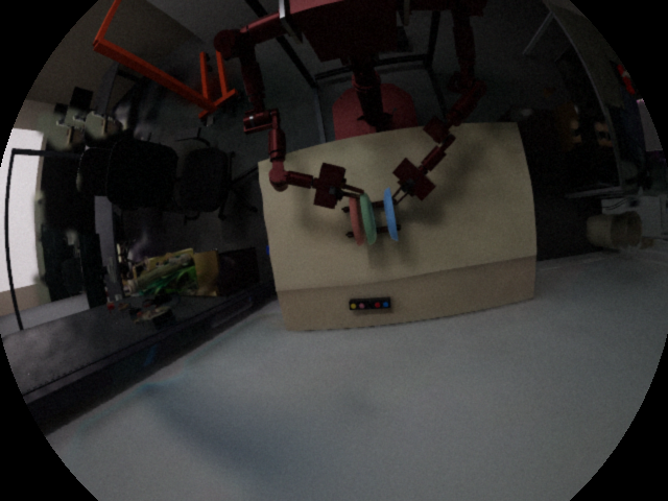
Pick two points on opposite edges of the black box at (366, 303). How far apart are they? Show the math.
Real size ≈ 17.2 cm
Edges: (349, 304), (391, 302)
Size in pixels = √((391 − 349)² + (304 − 302)²) = 42 px
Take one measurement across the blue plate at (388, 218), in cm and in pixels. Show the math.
Real size ≈ 17.2 cm
Edges: (385, 189), (394, 239)
Size in pixels = √((394 − 385)² + (239 − 189)²) = 51 px
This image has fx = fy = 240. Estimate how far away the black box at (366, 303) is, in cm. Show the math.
Distance = focal length × real size / size in pixels = 240 × 17.2 / 42 = 98.3 cm
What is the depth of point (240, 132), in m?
1.896
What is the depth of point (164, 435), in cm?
37.0
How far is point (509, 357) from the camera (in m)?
0.505
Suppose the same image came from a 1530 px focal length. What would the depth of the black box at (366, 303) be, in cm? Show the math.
Distance = focal length × real size / size in pixels = 1530 × 17.2 / 42 = 626.6 cm
